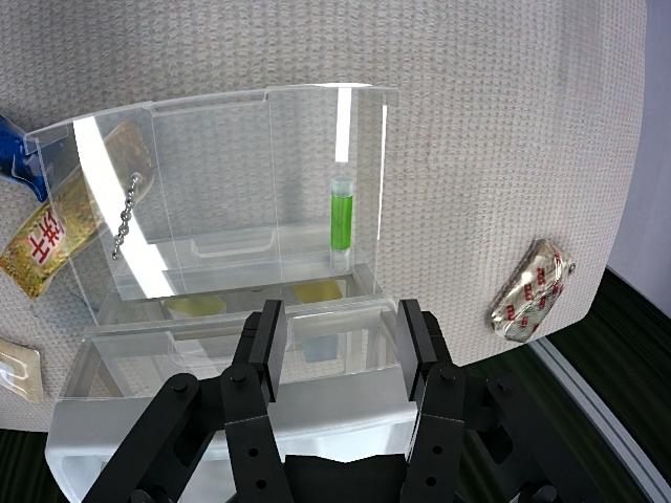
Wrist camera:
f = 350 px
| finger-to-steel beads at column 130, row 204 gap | 16.1 centimetres |
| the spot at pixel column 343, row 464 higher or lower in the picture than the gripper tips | lower |
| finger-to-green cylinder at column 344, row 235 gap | 10.9 centimetres |
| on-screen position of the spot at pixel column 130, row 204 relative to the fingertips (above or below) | above |
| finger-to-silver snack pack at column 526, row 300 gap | 37.4 centimetres |
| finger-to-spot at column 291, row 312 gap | 7.3 centimetres |
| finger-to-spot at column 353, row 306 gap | 7.5 centimetres |
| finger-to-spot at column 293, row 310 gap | 7.3 centimetres |
